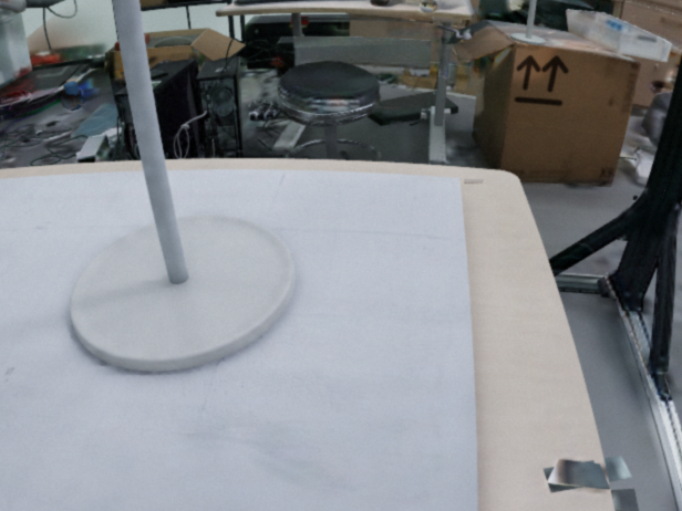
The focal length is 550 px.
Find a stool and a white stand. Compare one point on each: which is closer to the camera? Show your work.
Stool: at (311, 86), depth ~ 144.8 cm
White stand: at (132, 313), depth ~ 44.1 cm
Comparison: 44.1 < 144.8
Answer: white stand
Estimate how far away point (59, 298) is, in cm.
47.1
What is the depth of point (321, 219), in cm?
56.0
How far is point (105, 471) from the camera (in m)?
0.34
